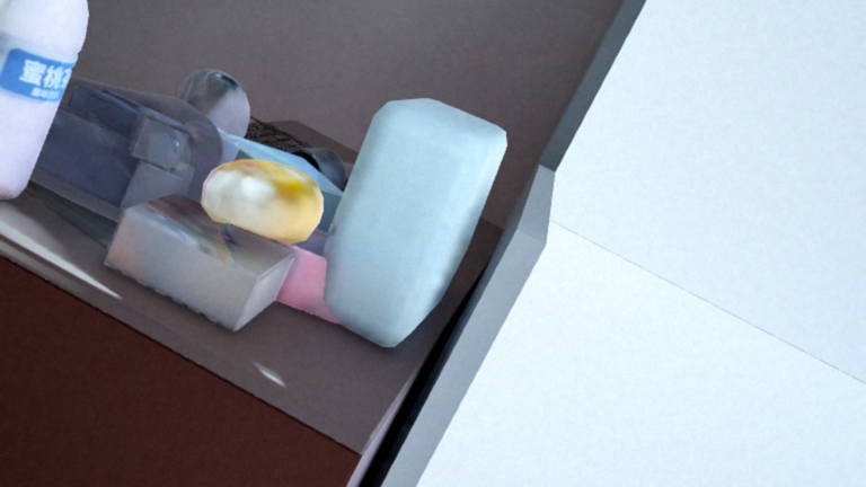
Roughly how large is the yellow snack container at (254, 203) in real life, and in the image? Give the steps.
True size ≈ 9.4 cm
Edge pixels: (205, 179), (322, 215)
Apparent size = √((322 - 205)² + (215 - 179)²) = 122 px
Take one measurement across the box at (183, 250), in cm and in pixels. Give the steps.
True size ≈ 15.1 cm
Edge pixels: (120, 217), (276, 298)
Apparent size = √((276 - 120)² + (298 - 217)²) = 176 px
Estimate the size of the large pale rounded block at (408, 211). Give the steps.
True size ≈ 23.1 cm
Edge pixels: (360, 334), (450, 106)
Apparent size = √((450 - 360)² + (334 - 106)²) = 245 px
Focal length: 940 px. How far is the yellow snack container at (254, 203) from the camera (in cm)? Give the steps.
Distance = focal length · true size / apparent size = 940 · 9.4 / 122 = 72.4 cm
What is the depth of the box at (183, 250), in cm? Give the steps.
Distance = focal length · true size / apparent size = 940 · 15.1 / 176 = 80.6 cm
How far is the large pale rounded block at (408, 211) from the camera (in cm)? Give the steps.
Distance = focal length · true size / apparent size = 940 · 23.1 / 245 = 88.6 cm
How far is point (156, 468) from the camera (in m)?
0.729
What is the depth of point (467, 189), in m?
0.826
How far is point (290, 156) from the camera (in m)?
1.082
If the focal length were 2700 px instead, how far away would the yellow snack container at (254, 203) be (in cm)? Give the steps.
Distance = focal length · true size / apparent size = 2700 · 9.4 / 122 = 208.0 cm
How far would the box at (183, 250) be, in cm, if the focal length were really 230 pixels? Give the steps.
Distance = focal length · true size / apparent size = 230 · 15.1 / 176 = 19.7 cm
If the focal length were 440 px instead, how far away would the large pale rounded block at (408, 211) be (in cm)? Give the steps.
Distance = focal length · true size / apparent size = 440 · 23.1 / 245 = 41.5 cm
